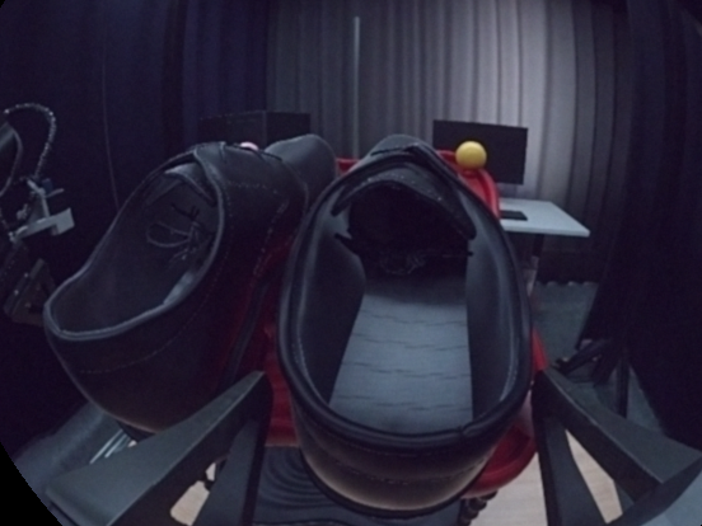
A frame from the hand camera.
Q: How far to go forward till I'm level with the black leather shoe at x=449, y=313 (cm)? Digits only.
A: 6.0
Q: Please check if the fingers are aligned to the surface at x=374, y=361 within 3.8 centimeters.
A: Yes.
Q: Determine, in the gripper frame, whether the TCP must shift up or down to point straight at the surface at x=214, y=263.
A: up
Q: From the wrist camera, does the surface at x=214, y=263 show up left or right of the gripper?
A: left
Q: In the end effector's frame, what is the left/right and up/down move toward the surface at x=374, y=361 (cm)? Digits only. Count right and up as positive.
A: (-1.1, -1.7)
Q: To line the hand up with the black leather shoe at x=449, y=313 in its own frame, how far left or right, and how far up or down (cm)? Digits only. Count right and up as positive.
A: (2.6, -1.5)
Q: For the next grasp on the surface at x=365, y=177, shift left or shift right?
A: left
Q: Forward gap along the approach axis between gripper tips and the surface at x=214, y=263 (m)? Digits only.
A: 0.022
